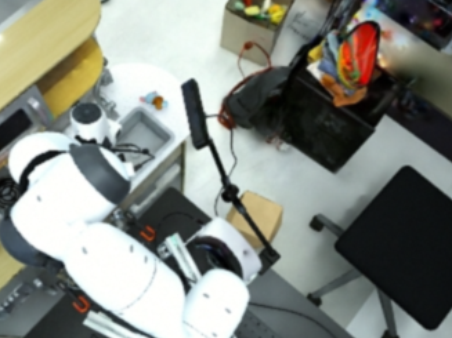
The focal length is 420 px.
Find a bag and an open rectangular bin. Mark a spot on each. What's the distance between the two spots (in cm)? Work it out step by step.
Bag: at (257, 86), depth ~ 189.4 cm
Open rectangular bin: at (230, 40), depth ~ 214.5 cm
Offset across the image ~ 33.3 cm
Depth offset = 214.5 - 189.4 = 25.1 cm
Distance = sqrt(offset across the image**2 + depth offset**2) = sqrt(33.3**2 + 25.1**2) = 41.7 cm
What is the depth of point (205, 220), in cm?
123.6
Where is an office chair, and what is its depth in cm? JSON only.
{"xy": [408, 249], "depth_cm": 148.2}
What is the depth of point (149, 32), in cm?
224.9
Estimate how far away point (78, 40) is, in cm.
105.4
